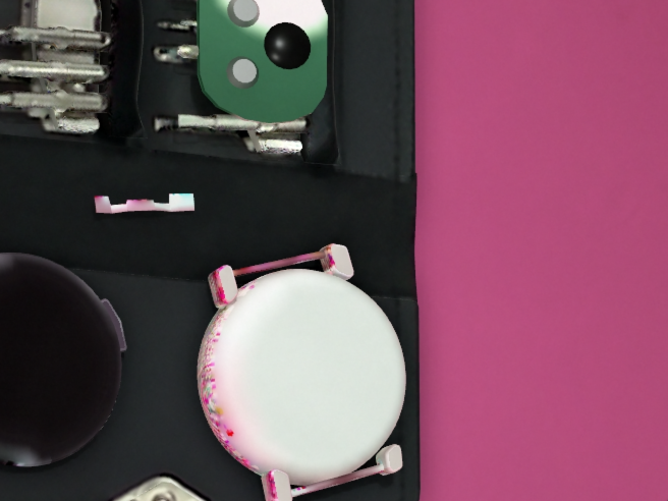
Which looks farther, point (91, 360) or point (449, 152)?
point (449, 152)

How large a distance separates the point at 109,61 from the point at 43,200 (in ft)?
0.096

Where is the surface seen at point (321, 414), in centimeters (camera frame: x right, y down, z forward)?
(-0.2, 3.1, 47.7)

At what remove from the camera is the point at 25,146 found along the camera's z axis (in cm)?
47.4

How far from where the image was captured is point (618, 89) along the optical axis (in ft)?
1.744

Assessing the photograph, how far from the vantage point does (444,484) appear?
498 mm

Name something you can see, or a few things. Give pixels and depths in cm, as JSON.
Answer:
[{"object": "white watch case", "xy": [270, 395], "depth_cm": 47.4}, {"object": "green white circuit board", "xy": [274, 61], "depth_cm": 48.8}, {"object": "black round watch glass", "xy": [19, 336], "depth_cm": 46.3}]

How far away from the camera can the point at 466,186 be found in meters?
0.513

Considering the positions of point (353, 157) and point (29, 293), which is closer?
point (29, 293)

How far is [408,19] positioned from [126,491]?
11.5 cm

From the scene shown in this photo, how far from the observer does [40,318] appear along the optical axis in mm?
465

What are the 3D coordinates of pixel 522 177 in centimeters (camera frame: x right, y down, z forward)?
(3.9, -1.5, 51.8)

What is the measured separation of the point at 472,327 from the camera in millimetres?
507

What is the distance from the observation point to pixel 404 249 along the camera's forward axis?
50.3 cm

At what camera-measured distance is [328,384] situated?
18.86 inches

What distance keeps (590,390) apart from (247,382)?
0.266 ft
